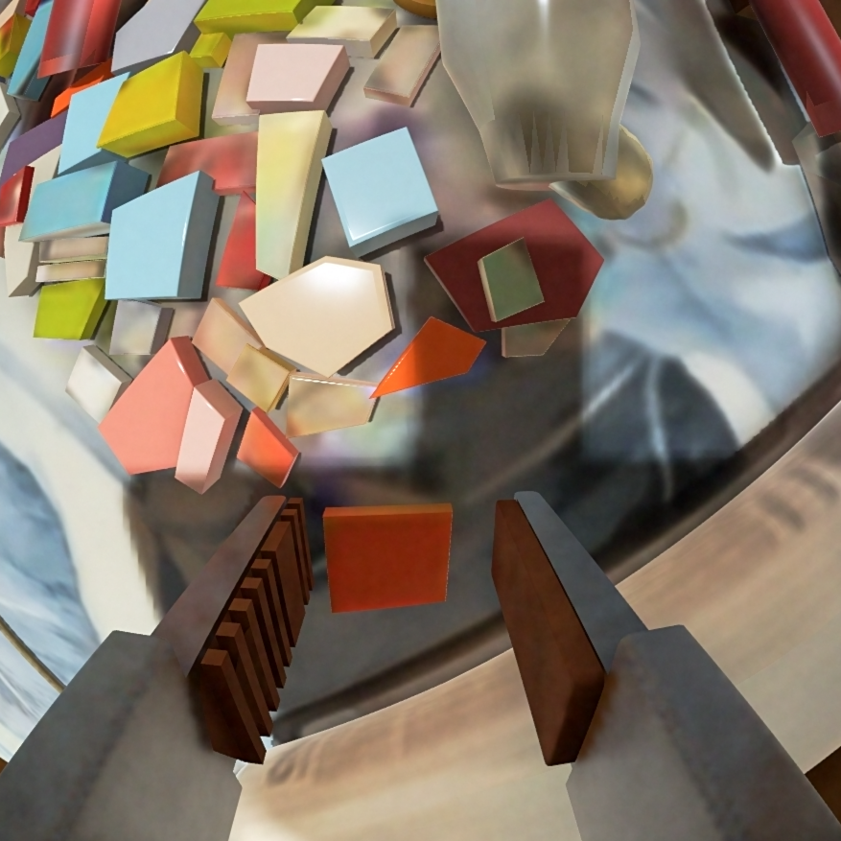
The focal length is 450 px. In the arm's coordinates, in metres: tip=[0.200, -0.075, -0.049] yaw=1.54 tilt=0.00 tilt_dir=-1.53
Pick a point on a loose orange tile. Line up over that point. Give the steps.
Loose orange tile: pixel (386, 572)
Spot straight below the gripper: (401, 524)
Offset right in the image ≈ -0.003 m
Offset up in the image ≈ -0.010 m
Image right, in the arm's axes = (cos(yaw), sin(yaw)) = (cos(1.54), sin(1.54)) = (0.031, 1.000)
Image up, in the arm's axes = (-sin(yaw), cos(yaw)) = (-1.000, 0.031)
Move = offset right × image right + offset up × image up = -0.003 × (0.031, 1.000) + (-0.010) × (-1.000, 0.031) = (0.010, -0.003) m
Target = tip + move = (0.200, -0.075) + (0.010, -0.003) = (0.210, -0.078) m
Length of the move = √(0.010² + (-0.003)²) = 0.010 m
Already lined up (within 0.02 m)? 0.010 < 0.02, so yes
